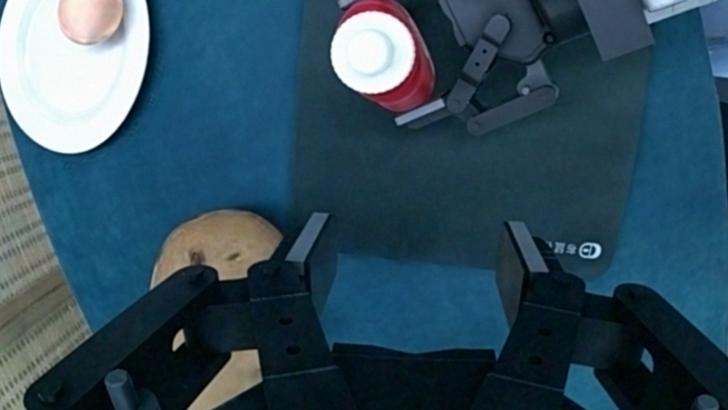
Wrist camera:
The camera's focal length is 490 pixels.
Input: Say whether the point at column 174, row 249 is less than 50 centimetres from the pincer tips.
Output: yes
Input: In the photo, does the point at column 631, row 159 appear to the left of the hand?
Output: no
Input: How far must I push the gripper forward so the fingertips line up with the point at column 515, row 180 in centimetres? No need to be exact. Tell me briefly.
Output: 25 centimetres more.
Input: Which way must you shift to be aligned with the point at column 515, row 180: left or right? Tell me briefly.
Output: I'd say right.
Input: Is the point at column 631, row 159 still farther away than 20 centimetres along the line the tool tip is pointing?
Output: yes
